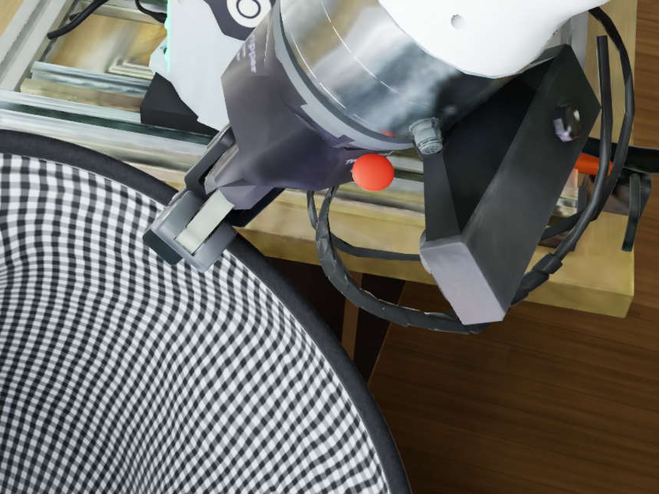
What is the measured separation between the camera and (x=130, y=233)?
60.3 cm

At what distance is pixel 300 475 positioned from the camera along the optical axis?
0.578 meters

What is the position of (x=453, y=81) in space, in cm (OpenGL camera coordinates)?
(4.2, 5.6, -41.2)

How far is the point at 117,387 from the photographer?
2.268 feet

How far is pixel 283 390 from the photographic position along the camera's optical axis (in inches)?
23.14

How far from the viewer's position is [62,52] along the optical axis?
1.066 meters

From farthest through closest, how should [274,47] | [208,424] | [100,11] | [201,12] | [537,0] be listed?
[100,11] > [201,12] > [208,424] > [274,47] > [537,0]

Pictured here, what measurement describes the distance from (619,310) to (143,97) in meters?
0.415

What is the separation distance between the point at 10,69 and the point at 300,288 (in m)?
0.352

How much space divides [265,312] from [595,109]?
182 mm

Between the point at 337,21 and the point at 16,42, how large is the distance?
0.676 metres

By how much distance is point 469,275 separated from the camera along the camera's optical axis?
1.448 feet

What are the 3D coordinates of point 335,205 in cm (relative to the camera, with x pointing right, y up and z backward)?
(0.5, 3.2, -94.8)

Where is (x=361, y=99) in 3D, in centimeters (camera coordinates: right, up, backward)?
(1.1, 5.2, -42.6)

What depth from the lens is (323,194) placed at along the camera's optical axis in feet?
3.120

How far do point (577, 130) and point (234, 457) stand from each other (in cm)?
24.5

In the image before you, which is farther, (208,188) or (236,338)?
(236,338)

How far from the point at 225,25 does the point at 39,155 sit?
0.325 meters

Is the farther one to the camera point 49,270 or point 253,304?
point 49,270

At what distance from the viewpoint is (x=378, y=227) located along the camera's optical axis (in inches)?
37.22

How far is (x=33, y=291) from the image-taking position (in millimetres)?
645

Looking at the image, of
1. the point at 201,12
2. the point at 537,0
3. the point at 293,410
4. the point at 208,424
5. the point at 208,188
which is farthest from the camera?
the point at 201,12
